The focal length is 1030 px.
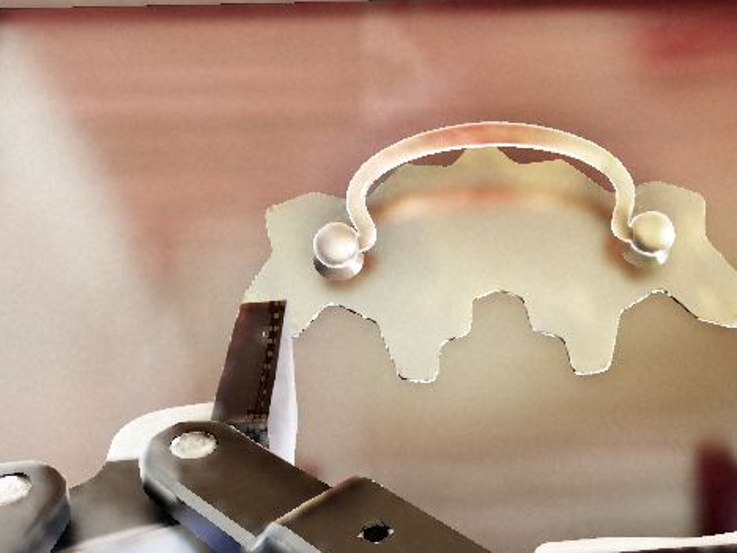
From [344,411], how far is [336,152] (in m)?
0.057

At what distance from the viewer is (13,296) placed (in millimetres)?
205

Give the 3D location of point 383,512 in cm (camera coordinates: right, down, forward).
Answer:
(0.1, 2.1, 9.4)

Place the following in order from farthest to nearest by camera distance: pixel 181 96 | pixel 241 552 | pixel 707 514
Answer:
pixel 181 96 > pixel 707 514 > pixel 241 552

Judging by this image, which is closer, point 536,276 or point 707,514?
point 707,514

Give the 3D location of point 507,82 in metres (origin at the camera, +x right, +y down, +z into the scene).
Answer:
(0.031, -0.043, 0.226)

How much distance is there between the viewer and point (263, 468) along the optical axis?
0.357ft

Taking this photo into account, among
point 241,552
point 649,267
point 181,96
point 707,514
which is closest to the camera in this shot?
point 241,552

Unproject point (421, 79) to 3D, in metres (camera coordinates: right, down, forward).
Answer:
(0.012, -0.044, 0.226)

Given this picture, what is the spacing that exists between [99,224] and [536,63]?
100 mm

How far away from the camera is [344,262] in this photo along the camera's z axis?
198 mm

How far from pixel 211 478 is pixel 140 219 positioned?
0.370 feet

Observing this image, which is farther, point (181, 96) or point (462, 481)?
point (181, 96)

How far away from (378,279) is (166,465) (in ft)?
0.322

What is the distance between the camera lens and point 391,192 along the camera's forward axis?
0.698ft

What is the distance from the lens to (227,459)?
111 mm

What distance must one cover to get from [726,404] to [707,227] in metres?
0.038

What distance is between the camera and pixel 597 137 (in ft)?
0.719

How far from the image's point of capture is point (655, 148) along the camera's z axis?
218 mm

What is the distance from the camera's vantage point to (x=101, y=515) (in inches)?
4.44

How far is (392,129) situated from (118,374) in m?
0.075

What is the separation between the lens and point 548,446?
0.622 feet
